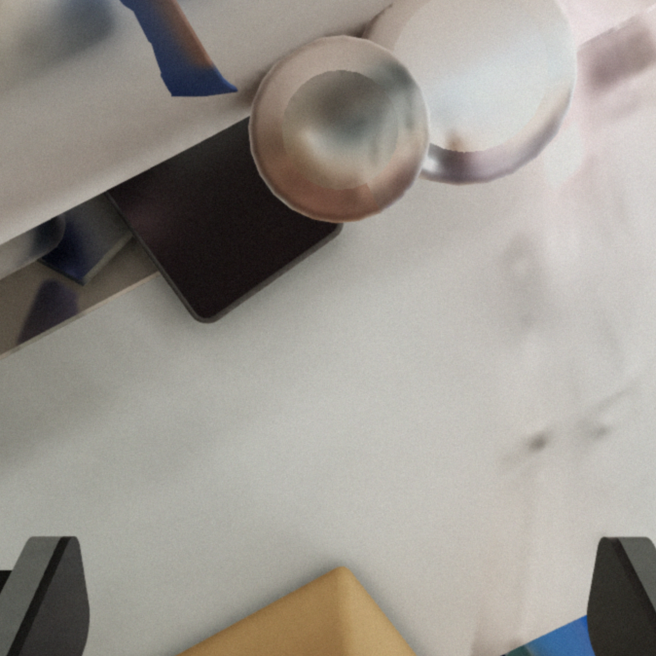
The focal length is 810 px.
What's the camera's distance to the point at (442, 11)? Give it in centimetres. Leave out the unit.
14.0
what depth is the point at (429, 292) at
Give it in centimetres. Leave out the unit.
36.1
I'd like to know the distance between the point at (525, 329) and the point at (196, 485). Give it in centimetres. Leave out the unit.
16.7
I'm checking: the point at (555, 260) further than 20 centimeters from the camera? Return a boolean.
True
